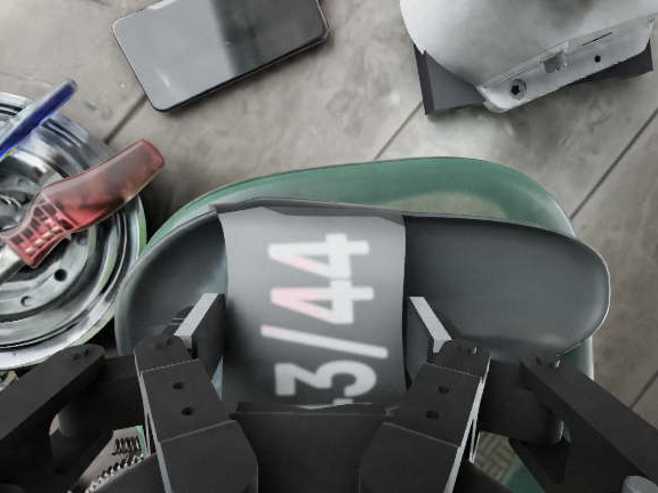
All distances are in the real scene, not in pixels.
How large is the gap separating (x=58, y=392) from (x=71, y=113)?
0.29m

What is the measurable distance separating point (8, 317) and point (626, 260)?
0.52 meters

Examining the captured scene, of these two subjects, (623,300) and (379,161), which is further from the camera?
(623,300)

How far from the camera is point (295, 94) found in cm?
33.4

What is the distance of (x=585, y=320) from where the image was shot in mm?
208

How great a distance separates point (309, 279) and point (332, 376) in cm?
3.6

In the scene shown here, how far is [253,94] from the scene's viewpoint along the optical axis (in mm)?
328

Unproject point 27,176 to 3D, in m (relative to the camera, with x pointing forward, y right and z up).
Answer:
(0.277, -0.203, 0.047)

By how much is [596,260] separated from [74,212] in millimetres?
295

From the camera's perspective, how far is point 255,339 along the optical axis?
5.87 inches

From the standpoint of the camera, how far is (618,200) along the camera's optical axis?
397mm

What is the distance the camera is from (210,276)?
174 mm

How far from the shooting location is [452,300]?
19.6 centimetres

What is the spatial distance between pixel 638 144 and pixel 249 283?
16.27 inches

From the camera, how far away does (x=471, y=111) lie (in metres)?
0.36

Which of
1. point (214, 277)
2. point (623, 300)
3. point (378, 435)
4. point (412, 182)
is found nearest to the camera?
point (378, 435)

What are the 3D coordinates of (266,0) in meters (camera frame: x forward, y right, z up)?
(0.315, -0.047, 0.186)

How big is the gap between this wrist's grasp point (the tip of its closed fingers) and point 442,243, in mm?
75

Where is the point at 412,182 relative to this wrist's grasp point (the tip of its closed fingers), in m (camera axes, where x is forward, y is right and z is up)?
(0.079, 0.052, 0.063)

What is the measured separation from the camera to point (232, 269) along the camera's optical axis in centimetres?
15.2

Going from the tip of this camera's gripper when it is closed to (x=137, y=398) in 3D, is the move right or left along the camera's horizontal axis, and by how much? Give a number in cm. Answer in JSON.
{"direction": "left", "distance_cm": 4.2}

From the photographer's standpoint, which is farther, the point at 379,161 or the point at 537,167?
the point at 537,167

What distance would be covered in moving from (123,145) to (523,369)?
0.31 metres

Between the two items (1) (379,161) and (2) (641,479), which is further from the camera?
(1) (379,161)

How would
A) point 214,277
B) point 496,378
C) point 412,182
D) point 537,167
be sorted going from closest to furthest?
point 496,378
point 214,277
point 412,182
point 537,167

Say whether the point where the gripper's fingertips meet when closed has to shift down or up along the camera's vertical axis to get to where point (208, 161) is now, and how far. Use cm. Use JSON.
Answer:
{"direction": "up", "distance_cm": 9.4}

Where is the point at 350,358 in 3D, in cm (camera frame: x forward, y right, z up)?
(14.7, 0.7, -3.9)
